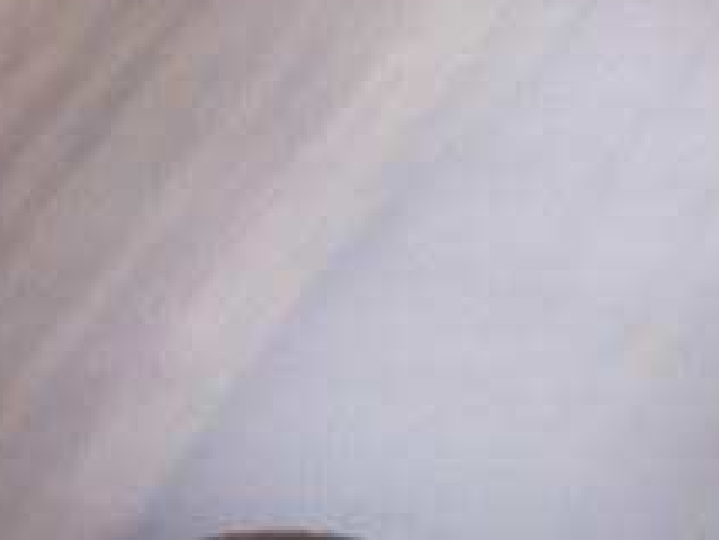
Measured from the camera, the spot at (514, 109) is 17 cm away.
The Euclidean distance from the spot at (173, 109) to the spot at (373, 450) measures 4 cm.
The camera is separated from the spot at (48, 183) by 17 cm.
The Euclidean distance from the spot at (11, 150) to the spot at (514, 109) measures 5 cm.
